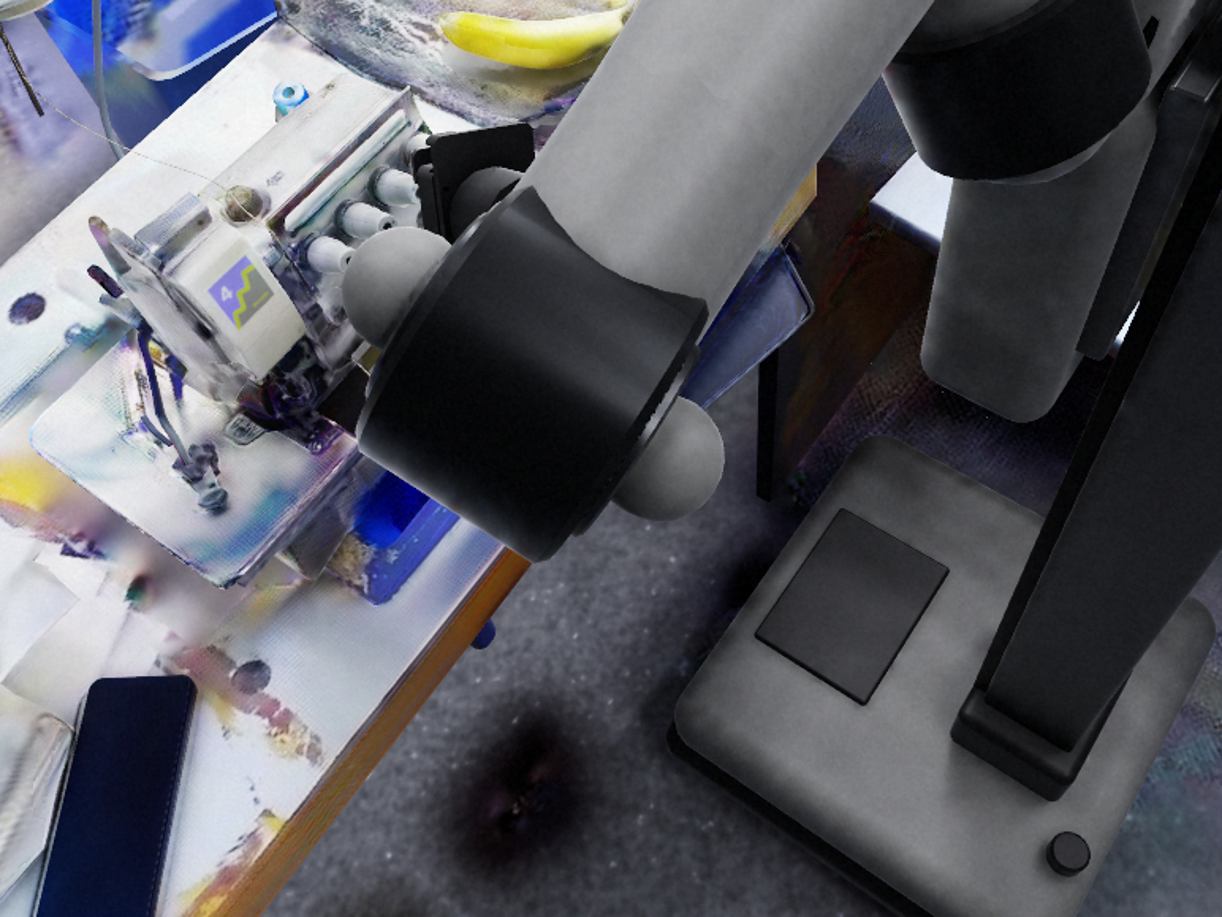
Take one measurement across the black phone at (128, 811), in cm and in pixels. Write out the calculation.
Physical span ≈ 7.7 cm
Opposite edges: (63, 799), (172, 820)
Span in pixels = √((172 − 63)² + (820 − 799)²) = 111 px
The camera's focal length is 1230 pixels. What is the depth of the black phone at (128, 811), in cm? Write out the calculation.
Depth = focal length × physical span ÷ span in pixels = 1230 × 7.7 ÷ 111 = 85.3 cm
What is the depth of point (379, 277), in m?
0.324
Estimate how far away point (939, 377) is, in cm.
81.7
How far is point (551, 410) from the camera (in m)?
0.299
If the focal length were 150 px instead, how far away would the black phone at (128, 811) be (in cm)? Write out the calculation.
Depth = focal length × physical span ÷ span in pixels = 150 × 7.7 ÷ 111 = 10.4 cm
